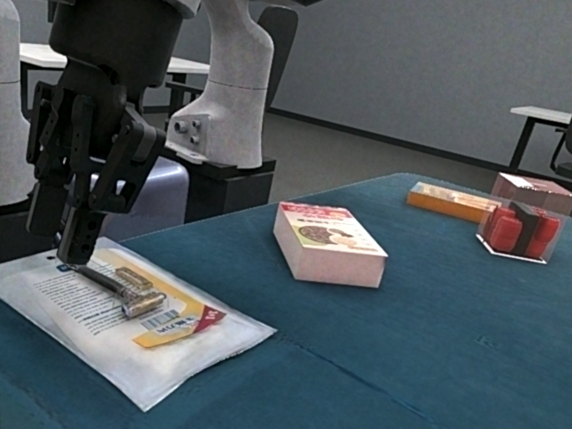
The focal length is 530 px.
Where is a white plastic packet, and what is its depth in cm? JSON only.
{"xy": [22, 283], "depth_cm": 49.8}
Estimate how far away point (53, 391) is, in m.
0.379
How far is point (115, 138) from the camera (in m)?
0.308
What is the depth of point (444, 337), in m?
0.535
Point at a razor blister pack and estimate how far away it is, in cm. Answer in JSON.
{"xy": [134, 290], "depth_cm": 48.3}
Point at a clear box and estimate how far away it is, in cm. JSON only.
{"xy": [523, 234], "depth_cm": 77.5}
